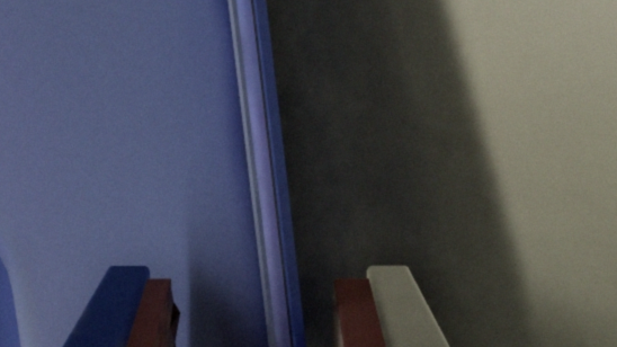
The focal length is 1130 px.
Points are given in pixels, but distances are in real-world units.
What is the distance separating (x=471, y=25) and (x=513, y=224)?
0.67 inches

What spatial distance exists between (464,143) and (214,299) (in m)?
0.025

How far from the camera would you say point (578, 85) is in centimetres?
8.6

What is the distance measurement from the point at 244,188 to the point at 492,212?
0.070ft

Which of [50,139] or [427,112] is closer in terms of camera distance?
[427,112]

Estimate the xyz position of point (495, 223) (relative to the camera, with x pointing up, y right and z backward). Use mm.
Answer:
(-4, 16, -96)

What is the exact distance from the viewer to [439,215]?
0.332 feet

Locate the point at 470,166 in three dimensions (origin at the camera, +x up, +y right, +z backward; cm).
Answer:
(0.1, 1.4, -9.7)

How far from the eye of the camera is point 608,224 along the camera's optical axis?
88 mm

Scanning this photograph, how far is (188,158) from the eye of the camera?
9.8 centimetres

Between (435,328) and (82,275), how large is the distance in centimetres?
4.7

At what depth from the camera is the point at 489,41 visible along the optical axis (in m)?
0.091

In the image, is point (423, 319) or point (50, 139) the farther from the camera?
point (50, 139)

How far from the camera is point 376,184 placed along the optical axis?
0.106 meters

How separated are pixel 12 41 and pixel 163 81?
31 mm

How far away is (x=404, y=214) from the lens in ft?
0.342

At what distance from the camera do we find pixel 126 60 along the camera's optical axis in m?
0.104

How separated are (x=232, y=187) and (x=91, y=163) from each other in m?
0.025

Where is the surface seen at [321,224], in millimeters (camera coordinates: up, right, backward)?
(-5, 1, -114)

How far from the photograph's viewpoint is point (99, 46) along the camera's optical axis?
10.8 centimetres
